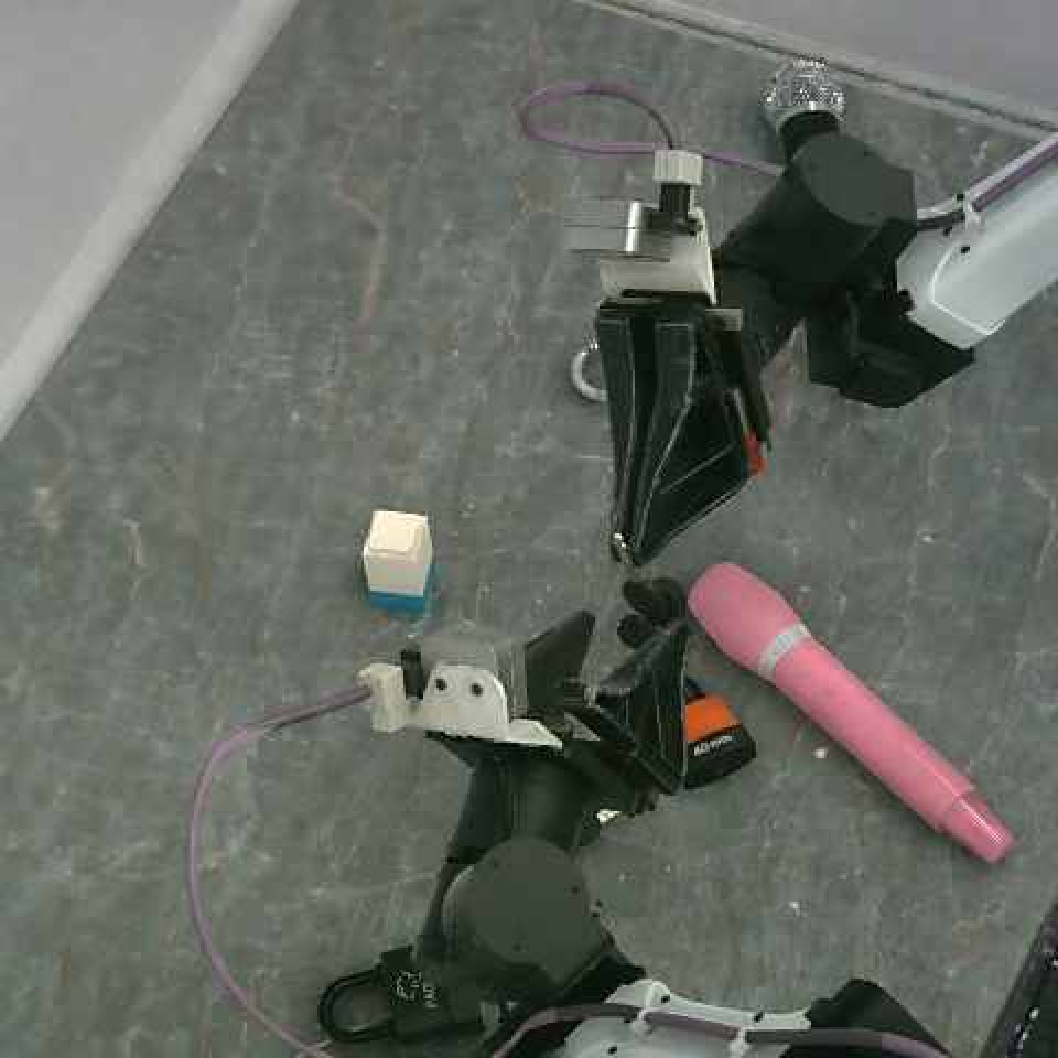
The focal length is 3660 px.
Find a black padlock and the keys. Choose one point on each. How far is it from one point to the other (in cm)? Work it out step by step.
Black padlock: pixel (419, 1026), depth ≈ 198.3 cm
Keys: pixel (664, 591), depth ≈ 181.7 cm
Difference across the image ≈ 26.6 cm
Depth difference = 198.3 − 181.7 = 16.6 cm
Total distance = √(difference across the image² + depth difference²) = √(26.6² + 16.6²) = 31.4 cm
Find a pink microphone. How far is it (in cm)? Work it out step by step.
Location: (748, 624)
Edges: (702, 575), (993, 862)
Apparent size = √((993 − 702)² + (862 − 575)²) = 409 px
True size ≈ 23.5 cm
Distance = focal length × true size ÷ apparent size = 3660 × 23.5 ÷ 409 = 210.3 cm
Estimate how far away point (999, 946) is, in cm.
199.5
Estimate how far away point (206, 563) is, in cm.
219.8
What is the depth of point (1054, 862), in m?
2.020
